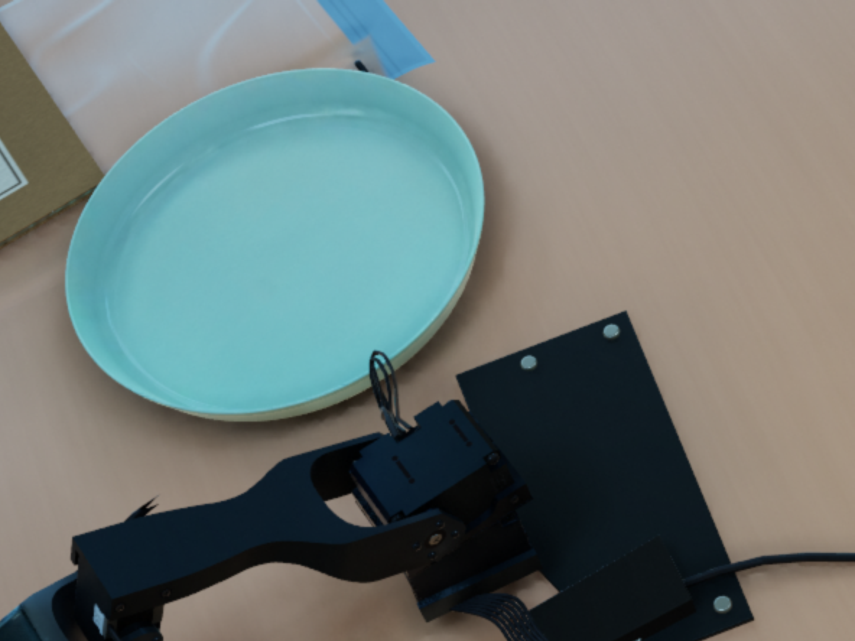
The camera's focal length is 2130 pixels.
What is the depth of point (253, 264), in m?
0.917
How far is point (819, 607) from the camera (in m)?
0.792
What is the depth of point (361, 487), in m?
0.753
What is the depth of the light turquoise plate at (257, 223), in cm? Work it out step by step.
Real size ≈ 18.4 cm
Opposite edges: (82, 344), (473, 148)
Size in pixels = sqrt((473 - 82)^2 + (344 - 148)^2) = 437 px
Depth = focal length * real size / size in pixels = 2130 * 18.4 / 437 = 89.7 cm
